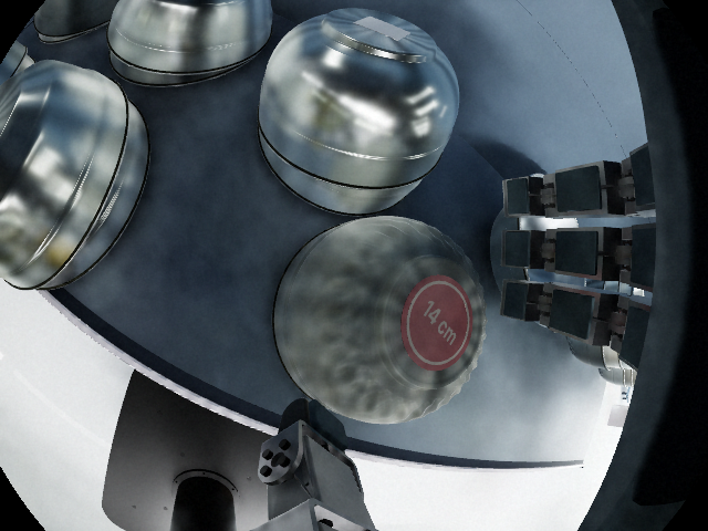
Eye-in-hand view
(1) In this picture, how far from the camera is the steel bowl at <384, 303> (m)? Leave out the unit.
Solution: 0.121
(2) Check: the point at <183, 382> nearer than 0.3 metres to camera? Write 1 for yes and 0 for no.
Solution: 1
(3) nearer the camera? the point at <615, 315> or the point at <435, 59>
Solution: point at <615, 315>
